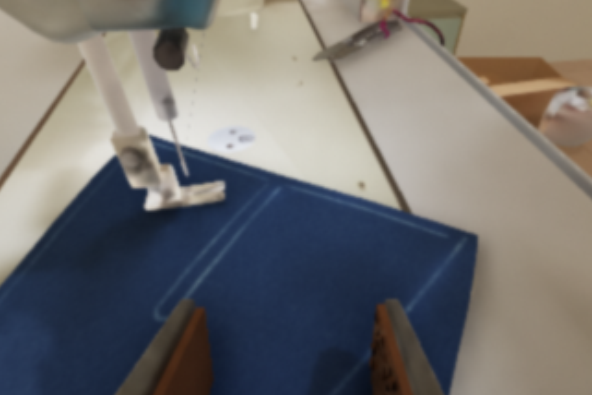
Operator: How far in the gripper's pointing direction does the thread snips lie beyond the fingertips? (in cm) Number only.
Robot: 22.4
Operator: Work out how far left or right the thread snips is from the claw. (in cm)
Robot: 3.0 right
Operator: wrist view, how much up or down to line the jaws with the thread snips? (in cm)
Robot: 8.9 up
